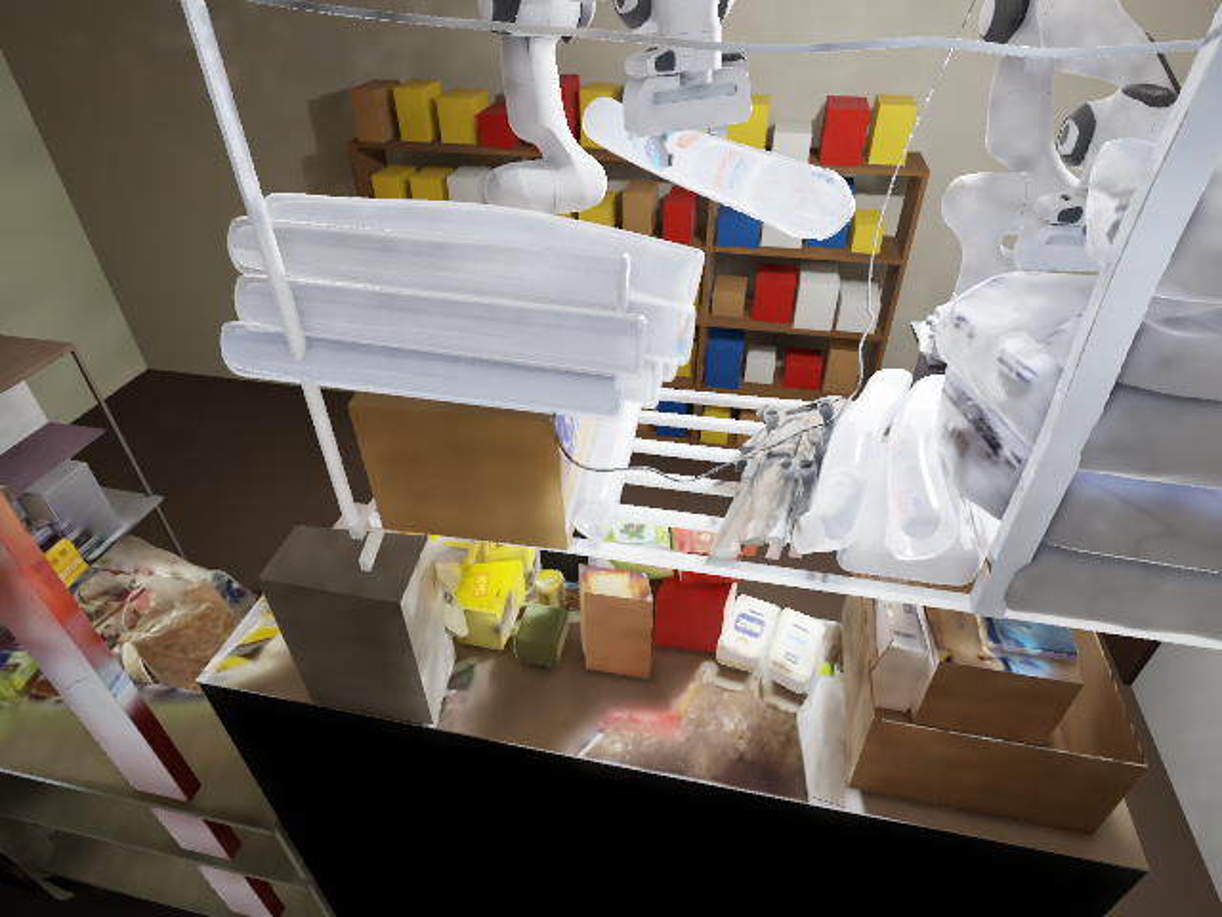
Input: Length of the white packet at (795, 675)? Reply in plain English.
Output: 17 cm or so.
Input: need width of the white packet at (795, 675)
Reply in plain English.
Output: Roughly 10 cm.
